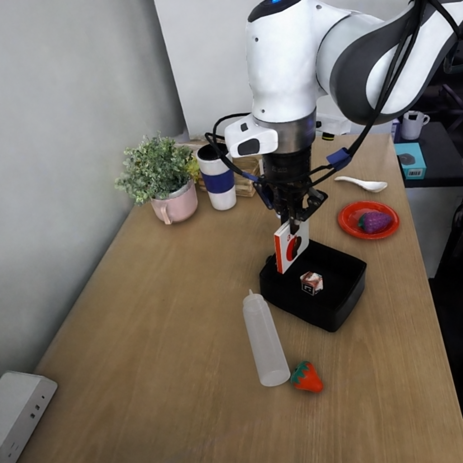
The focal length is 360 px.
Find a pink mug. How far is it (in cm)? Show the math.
Pixel: (165, 208)
Edges: (156, 215), (196, 195)
Size in the image = √((196 - 156)² + (215 - 195)²) = 45 px
Physical size ≈ 11.7 cm
Depth = focal length · physical size / size in the image = 360 · 11.7 / 45 = 93.6 cm
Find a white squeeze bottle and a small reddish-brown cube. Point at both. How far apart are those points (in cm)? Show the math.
White squeeze bottle: pixel (274, 370), depth ≈ 56.1 cm
Small reddish-brown cube: pixel (316, 281), depth ≈ 68.6 cm
Offset across the image ≈ 15.6 cm
Depth offset = 68.6 - 56.1 = 12.5 cm
Distance = √(offset across the image² + depth offset²) = √(15.6² + 12.5²) = 20.0 cm
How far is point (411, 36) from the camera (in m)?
0.339
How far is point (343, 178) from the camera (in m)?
0.962
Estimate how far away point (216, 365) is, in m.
0.638
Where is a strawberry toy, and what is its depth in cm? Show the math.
Pixel: (309, 378)
Edges: (293, 386), (316, 374)
Size in the image = √((316 - 293)² + (386 - 374)²) = 26 px
Physical size ≈ 4.1 cm
Depth = focal length · physical size / size in the image = 360 · 4.1 / 26 = 56.8 cm
